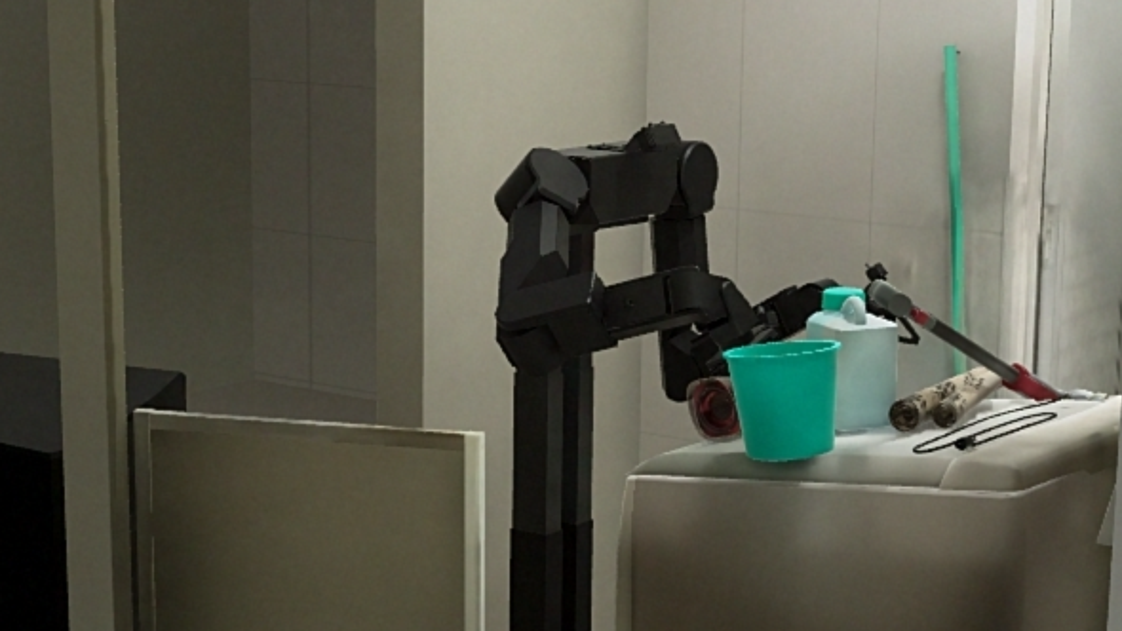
1. Determine whether the turquoise tub is narrower than 0.095 meters. Answer in JSON.
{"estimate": false}
2. Find the depth of the long green pole. Use m. Answer in JSON.
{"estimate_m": 4.80}
3. Find the distance between the turquoise tub and the camera. Use m. Answer in JSON.
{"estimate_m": 3.37}
4. How far is it from the turquoise tub at pixel (x=767, y=377) over to the long green pole at pixel (x=953, y=158) in m? Answer in JSON.
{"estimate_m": 1.59}
